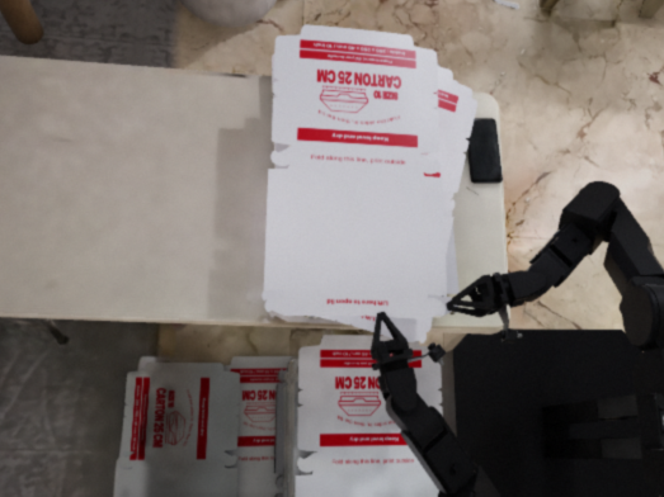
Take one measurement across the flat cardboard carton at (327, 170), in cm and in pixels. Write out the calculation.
Real size ~ 33.3 cm
Opposite edges: (268, 169), (427, 173)
Size in pixels = sqrt((427 - 268)**2 + (173 - 169)**2) = 159 px
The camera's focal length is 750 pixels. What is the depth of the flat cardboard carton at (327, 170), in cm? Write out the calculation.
Distance from the camera = focal length * real size / size in pixels = 750 * 33.3 / 159 = 157.1 cm
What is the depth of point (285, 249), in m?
1.487
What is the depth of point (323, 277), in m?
1.475
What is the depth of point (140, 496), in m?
2.169
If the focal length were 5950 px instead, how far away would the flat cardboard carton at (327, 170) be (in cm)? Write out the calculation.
Distance from the camera = focal length * real size / size in pixels = 5950 * 33.3 / 159 = 1246.1 cm
